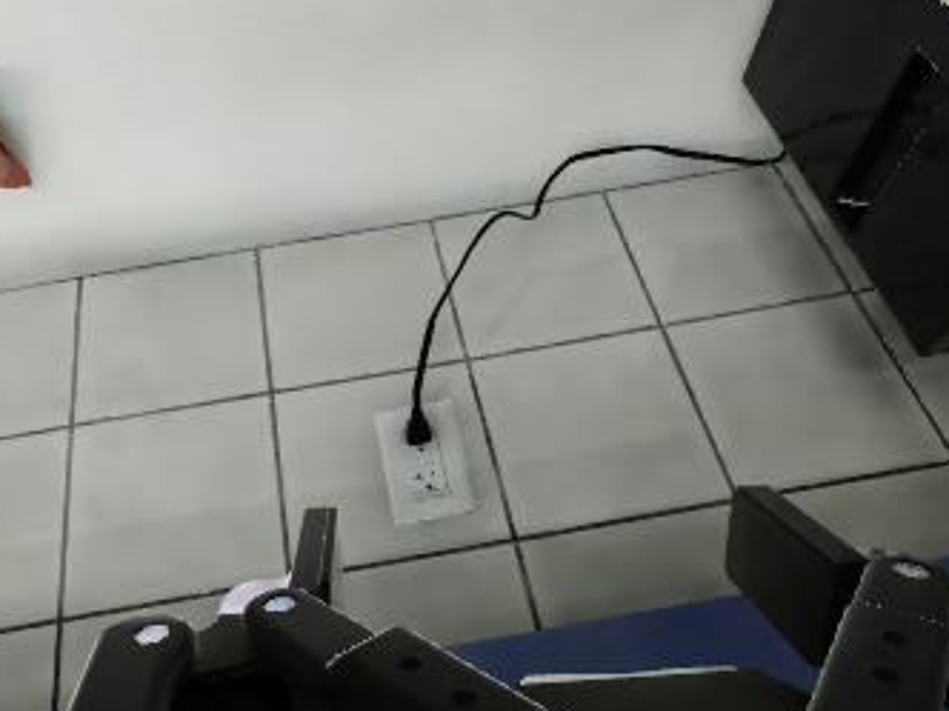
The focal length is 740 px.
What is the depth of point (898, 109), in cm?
57.0
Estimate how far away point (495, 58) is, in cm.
68.9
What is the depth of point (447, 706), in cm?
8.3
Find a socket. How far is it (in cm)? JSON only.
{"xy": [438, 466], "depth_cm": 68.0}
